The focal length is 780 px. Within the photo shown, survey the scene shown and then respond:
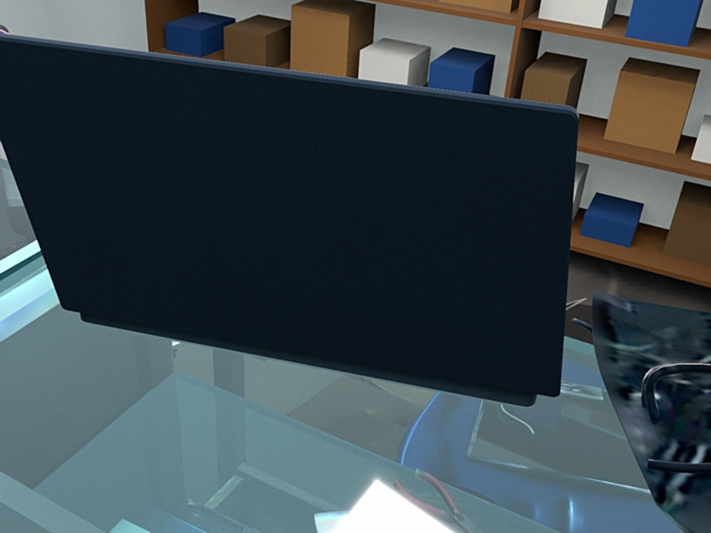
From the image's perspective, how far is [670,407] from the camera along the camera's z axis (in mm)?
600

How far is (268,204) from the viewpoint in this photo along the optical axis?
52.1 cm

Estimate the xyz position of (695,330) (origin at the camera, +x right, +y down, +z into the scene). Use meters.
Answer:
(0.293, 0.055, 0.674)

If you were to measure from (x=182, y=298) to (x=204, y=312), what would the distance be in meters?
0.021

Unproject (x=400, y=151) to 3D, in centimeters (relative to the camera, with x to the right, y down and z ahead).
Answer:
(2.7, -6.8, 46.5)

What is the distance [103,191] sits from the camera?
550mm

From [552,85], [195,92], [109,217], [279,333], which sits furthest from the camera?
[552,85]

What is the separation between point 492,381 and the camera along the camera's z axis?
594mm

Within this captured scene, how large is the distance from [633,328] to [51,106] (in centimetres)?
50.8

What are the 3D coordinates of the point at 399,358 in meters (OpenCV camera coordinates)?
(0.034, 0.071, 0.602)

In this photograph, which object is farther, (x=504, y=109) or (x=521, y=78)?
(x=521, y=78)

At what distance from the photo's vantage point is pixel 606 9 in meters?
2.501

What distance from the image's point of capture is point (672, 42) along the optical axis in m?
2.382

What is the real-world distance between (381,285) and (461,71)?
2.345 metres

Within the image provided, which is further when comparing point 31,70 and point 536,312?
point 536,312

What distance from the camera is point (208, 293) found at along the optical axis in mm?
601

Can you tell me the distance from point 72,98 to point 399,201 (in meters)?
0.217

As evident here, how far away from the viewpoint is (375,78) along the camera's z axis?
294.8 centimetres

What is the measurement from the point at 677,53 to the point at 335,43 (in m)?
1.213

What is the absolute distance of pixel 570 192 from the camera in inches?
18.00

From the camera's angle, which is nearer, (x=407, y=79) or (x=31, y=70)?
(x=31, y=70)

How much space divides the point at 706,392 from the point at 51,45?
52.5 cm

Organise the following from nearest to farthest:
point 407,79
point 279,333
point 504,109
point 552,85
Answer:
point 504,109
point 279,333
point 552,85
point 407,79
